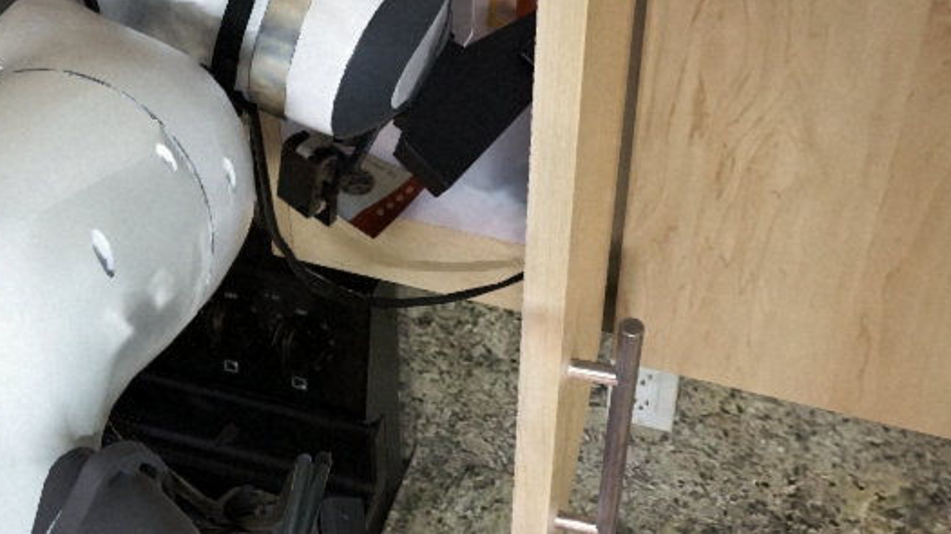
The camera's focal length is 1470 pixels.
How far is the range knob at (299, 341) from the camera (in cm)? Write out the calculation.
True size ≈ 5.1 cm
Edges: (292, 318), (307, 367)
Size in pixels = √((307 − 292)² + (367 − 318)²) = 51 px
Depth = focal length × true size ÷ size in pixels = 1470 × 5.1 ÷ 51 = 147.0 cm
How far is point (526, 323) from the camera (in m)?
0.64
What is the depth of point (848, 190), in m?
0.84
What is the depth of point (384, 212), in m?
1.00
